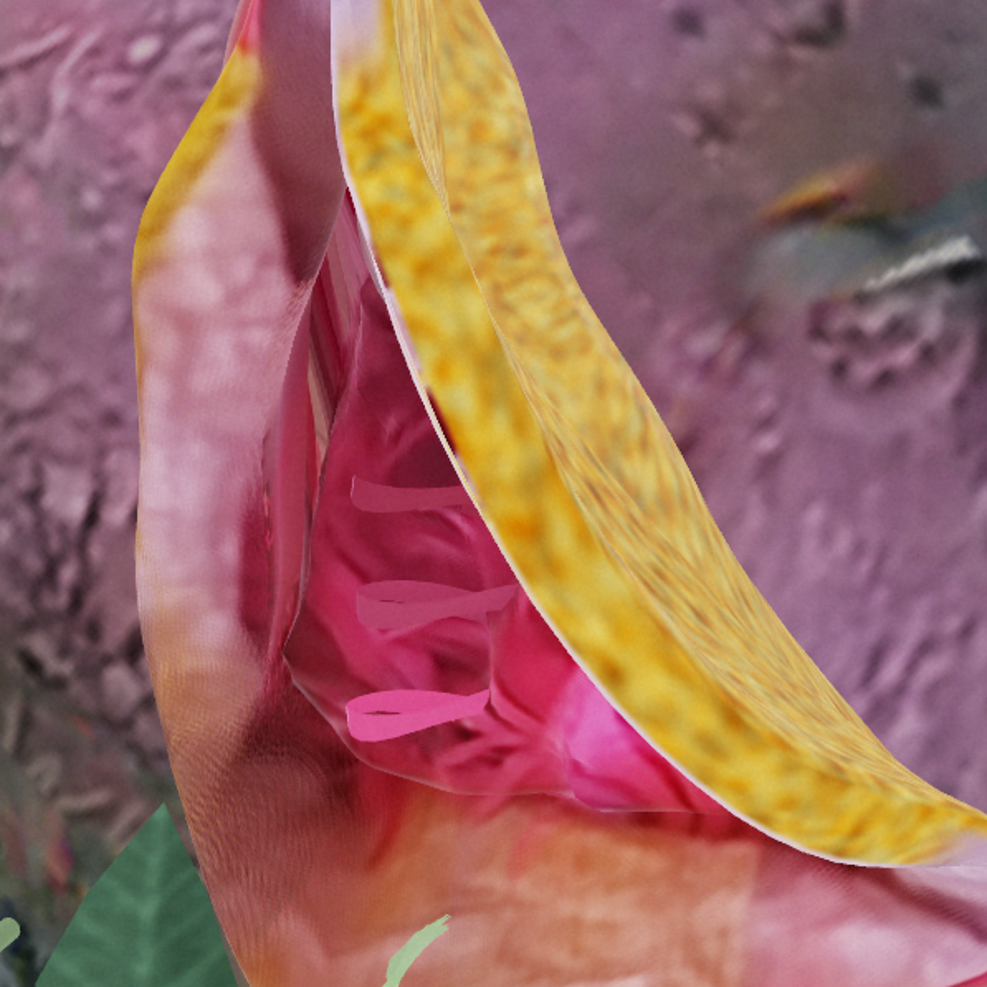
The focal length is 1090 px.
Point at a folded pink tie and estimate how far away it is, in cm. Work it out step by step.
Position in the image: (392, 615)
Opposite edges: (357, 605), (505, 605)
Size in the image = 505 − 357 = 148 px
Physical size ≈ 5.3 cm
Depth = focal length × physical size ÷ size in the image = 1090 × 5.3 ÷ 148 = 39.0 cm
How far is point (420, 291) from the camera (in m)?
0.18
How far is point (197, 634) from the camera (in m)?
0.36
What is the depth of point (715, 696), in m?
0.18
